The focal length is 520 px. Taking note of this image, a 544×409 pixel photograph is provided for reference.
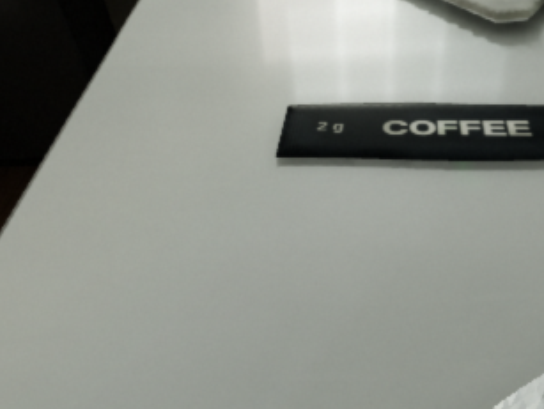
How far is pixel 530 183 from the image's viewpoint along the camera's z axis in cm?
17.4

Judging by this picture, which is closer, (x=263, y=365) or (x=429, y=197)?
(x=263, y=365)

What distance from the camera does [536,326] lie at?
5.50 inches

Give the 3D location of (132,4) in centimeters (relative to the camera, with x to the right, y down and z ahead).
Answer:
(-33.0, -47.1, 119.2)

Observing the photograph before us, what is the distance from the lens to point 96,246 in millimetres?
179

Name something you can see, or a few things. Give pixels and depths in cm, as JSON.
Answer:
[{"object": "black strip", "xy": [302, 128], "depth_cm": 20.5}]

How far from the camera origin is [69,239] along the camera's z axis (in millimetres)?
183

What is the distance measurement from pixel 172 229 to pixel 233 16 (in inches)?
6.21

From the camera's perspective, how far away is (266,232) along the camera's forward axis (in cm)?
17.3

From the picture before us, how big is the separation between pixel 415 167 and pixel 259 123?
67 millimetres

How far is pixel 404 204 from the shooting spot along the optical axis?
6.86 inches

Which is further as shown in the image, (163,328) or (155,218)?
(155,218)

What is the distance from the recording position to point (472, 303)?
14.6 cm

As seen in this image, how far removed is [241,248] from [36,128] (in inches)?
47.66

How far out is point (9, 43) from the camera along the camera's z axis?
1.065 metres

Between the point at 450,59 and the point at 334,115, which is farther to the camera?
the point at 450,59

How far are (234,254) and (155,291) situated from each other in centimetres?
2.7

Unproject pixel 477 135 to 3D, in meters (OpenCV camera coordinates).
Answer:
(0.074, -0.025, 0.189)
